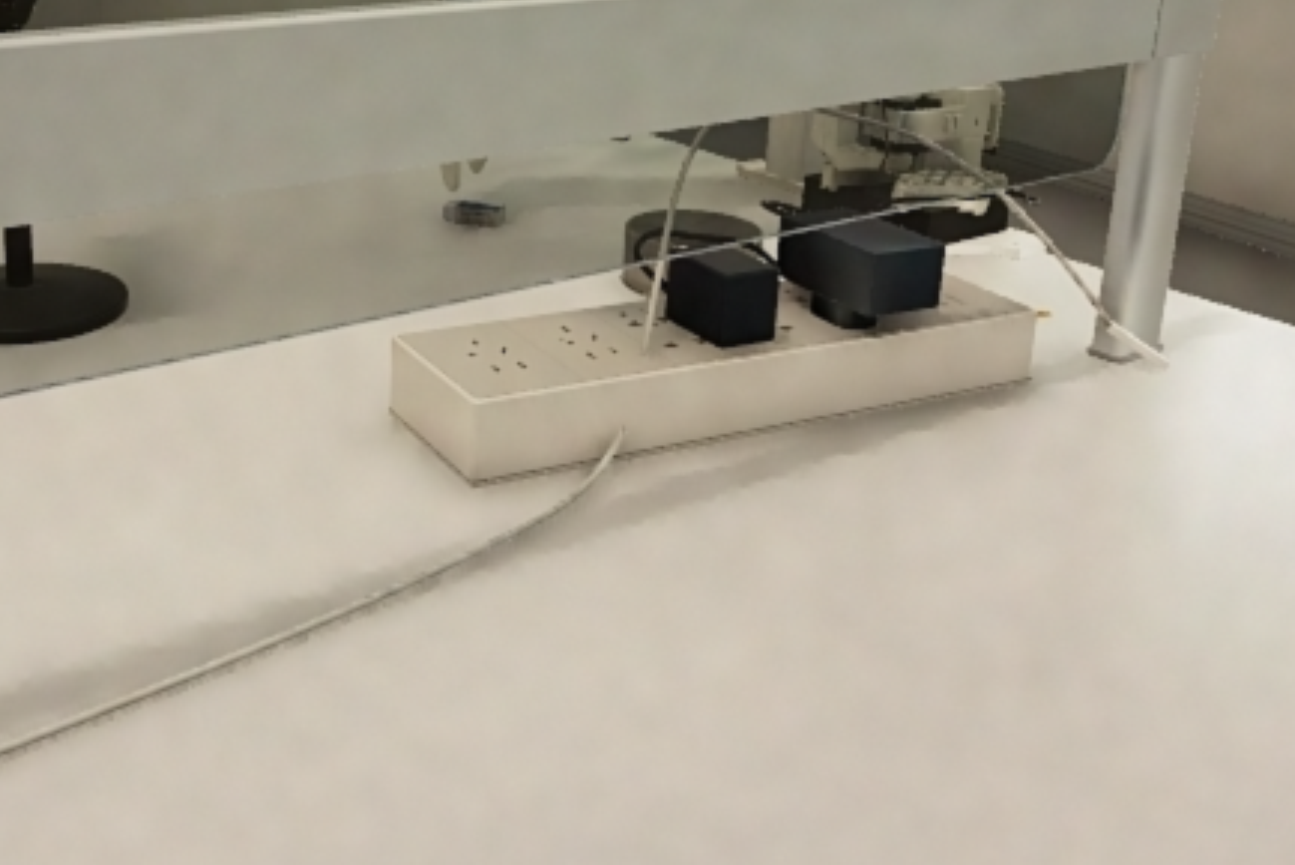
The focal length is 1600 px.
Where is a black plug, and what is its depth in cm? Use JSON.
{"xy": [728, 306], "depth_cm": 68.6}
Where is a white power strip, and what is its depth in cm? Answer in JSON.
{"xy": [593, 363], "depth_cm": 67.2}
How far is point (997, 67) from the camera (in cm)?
67.9
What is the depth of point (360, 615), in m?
0.545
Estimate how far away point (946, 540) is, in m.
0.610
